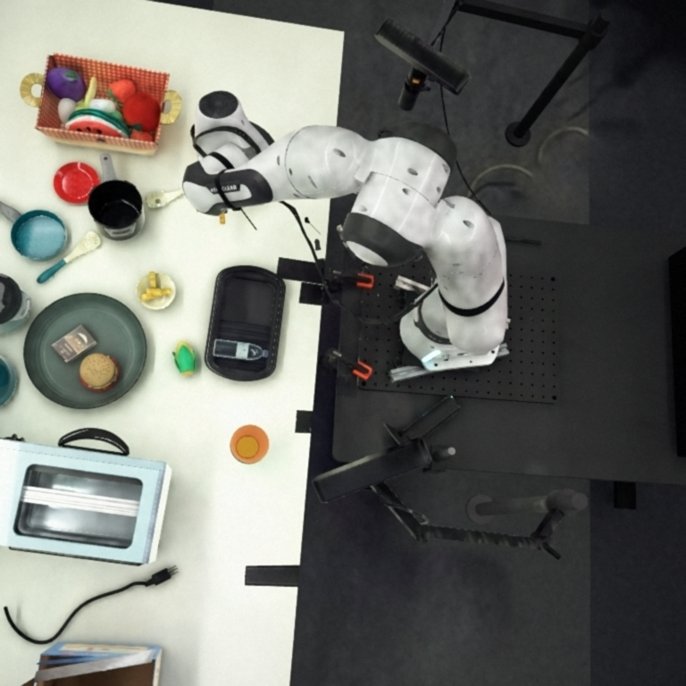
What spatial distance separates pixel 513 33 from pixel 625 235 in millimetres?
1381

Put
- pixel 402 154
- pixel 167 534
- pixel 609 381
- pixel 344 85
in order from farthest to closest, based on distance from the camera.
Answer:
pixel 344 85 → pixel 609 381 → pixel 167 534 → pixel 402 154

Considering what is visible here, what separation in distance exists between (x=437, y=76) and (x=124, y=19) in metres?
0.956

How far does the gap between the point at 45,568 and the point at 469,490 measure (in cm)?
138.4

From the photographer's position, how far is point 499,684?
241.7 cm

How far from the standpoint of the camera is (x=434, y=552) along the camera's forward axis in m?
2.479

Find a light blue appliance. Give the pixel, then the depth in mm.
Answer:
[154, 499], 1448 mm

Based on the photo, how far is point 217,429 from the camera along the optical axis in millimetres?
1695

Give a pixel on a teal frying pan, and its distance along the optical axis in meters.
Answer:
[26, 234], 1.727 meters

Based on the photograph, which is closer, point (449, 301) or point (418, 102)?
point (449, 301)

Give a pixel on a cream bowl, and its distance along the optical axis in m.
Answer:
(165, 284), 1.737 m

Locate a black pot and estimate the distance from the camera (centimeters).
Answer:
(121, 200), 177.1 centimeters

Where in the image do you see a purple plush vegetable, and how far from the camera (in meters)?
(65,84), 1.703 meters

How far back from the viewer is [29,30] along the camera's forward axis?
1.838 m

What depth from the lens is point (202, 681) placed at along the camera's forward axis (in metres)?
1.577

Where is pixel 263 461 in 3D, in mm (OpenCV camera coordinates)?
(-170, 252, 1693)

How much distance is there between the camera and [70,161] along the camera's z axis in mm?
1782

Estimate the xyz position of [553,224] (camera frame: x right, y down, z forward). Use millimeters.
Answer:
(502, -282, 1893)

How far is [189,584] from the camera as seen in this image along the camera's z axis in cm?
161.5

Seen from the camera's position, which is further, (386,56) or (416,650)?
(386,56)

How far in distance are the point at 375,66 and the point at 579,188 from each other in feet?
2.796

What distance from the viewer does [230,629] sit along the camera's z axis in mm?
1607
